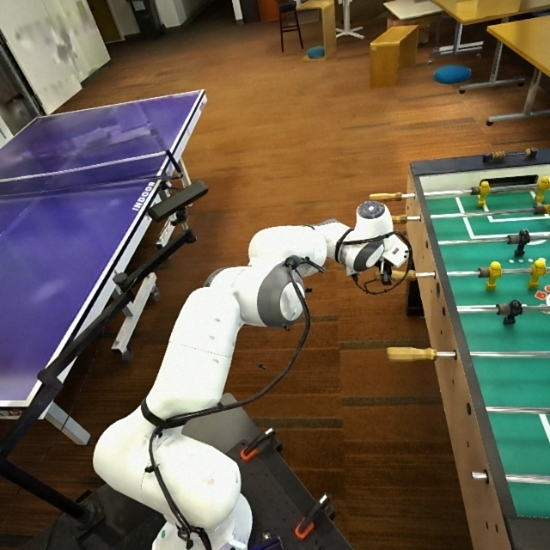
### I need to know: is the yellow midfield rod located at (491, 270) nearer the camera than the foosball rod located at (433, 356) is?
Nope.

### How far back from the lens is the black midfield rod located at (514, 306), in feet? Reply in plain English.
The black midfield rod located at (514, 306) has a depth from the camera of 3.5 feet.

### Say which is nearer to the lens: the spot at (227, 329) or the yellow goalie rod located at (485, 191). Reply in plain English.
Of the spot at (227, 329) and the yellow goalie rod located at (485, 191), the one in front from the camera's view is the spot at (227, 329).

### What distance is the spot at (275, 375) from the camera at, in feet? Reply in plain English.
From the viewpoint of this photo, the spot at (275, 375) is 6.6 feet away.

